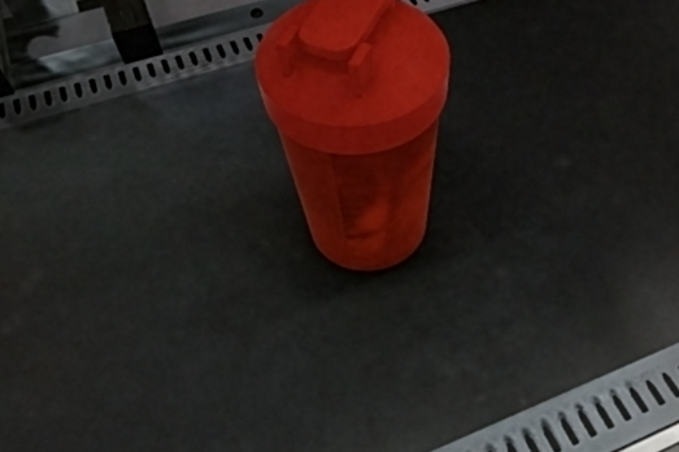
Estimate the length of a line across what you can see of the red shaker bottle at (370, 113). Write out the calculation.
True span ≈ 8.7 cm
Endpoints: (283, 145), (447, 85)
Span in pixels = √((447 - 283)² + (145 - 85)²) = 175 px
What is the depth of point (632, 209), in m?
0.46
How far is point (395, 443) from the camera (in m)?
0.37
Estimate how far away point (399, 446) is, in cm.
36.7
